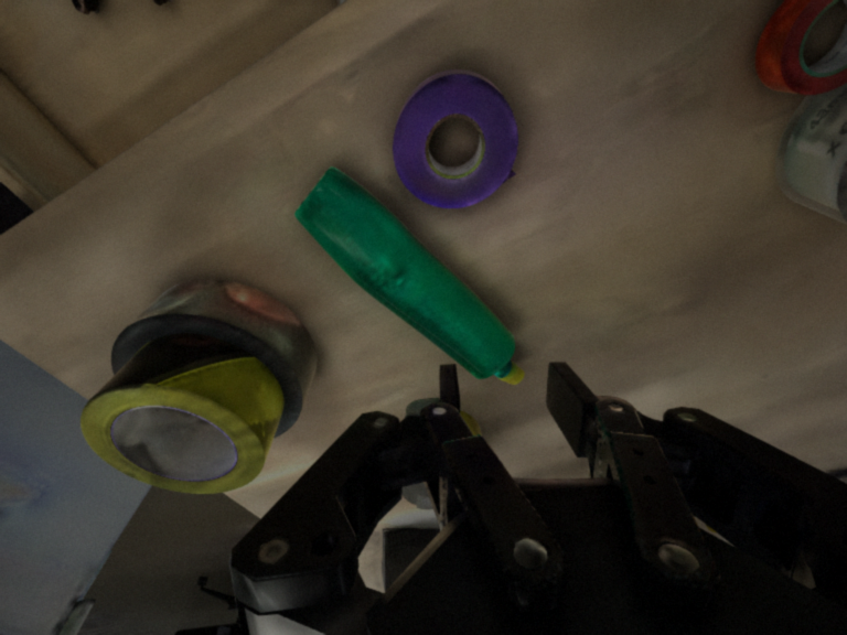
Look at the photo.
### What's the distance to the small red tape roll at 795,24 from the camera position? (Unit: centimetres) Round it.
19

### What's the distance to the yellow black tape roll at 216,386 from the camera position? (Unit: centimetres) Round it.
24

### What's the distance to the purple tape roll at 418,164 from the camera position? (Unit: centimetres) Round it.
22

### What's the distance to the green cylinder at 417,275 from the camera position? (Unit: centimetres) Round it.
26

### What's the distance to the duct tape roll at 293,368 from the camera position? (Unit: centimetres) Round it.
28

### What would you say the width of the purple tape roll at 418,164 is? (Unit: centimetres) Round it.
7

